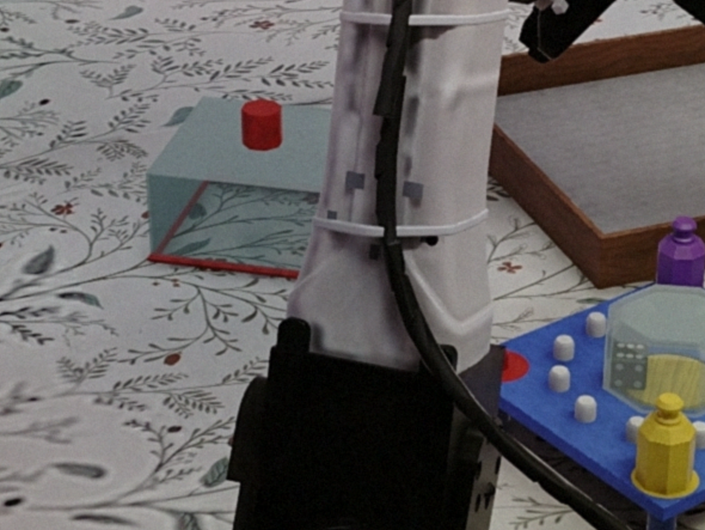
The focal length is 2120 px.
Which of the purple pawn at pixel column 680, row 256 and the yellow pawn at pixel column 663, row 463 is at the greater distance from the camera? It's the purple pawn.
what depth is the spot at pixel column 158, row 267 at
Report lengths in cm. That's 110.3 centimetres.
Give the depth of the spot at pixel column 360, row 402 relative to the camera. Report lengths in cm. Approximately 70.3 centimetres.
